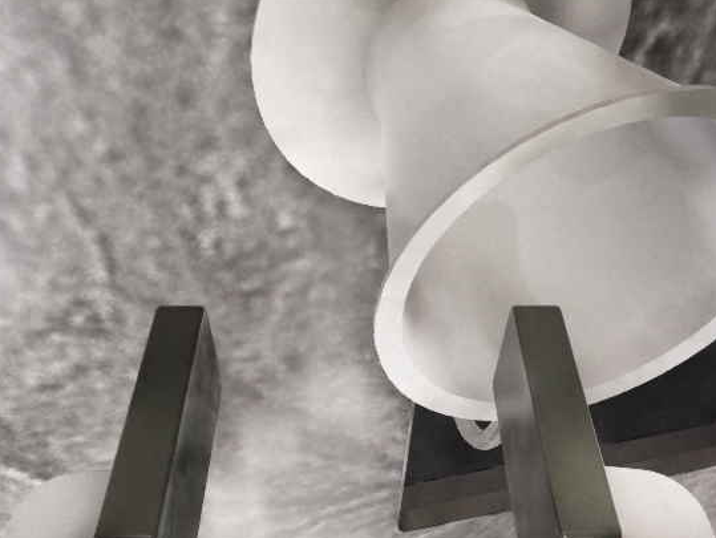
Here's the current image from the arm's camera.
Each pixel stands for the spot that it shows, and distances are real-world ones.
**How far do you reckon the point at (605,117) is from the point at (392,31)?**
73 millimeters.

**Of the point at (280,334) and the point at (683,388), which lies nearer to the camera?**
The point at (280,334).

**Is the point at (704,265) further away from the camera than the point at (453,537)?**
Nope.

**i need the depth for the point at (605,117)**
85 millimeters.

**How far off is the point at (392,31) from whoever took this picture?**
146 millimeters.

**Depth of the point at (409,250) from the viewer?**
94 millimeters.

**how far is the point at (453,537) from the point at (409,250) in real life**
329 millimeters.

